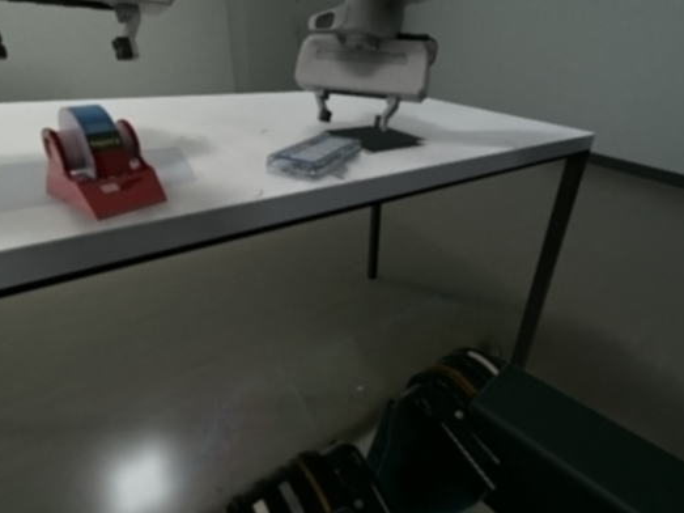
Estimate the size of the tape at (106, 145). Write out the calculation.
Physical span ≈ 10.0 cm
Edge pixels: (81, 106), (112, 216)
Span in pixels = √((112 − 81)² + (216 − 106)²) = 114 px
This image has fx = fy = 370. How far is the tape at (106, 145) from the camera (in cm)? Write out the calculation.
Distance from the camera = focal length × physical span / span in pixels = 370 × 10.0 / 114 = 32.5 cm
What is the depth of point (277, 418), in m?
0.939
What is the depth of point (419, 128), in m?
0.689
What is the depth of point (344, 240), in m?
1.785
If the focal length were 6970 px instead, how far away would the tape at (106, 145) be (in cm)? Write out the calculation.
Distance from the camera = focal length × physical span / span in pixels = 6970 × 10.0 / 114 = 611.4 cm
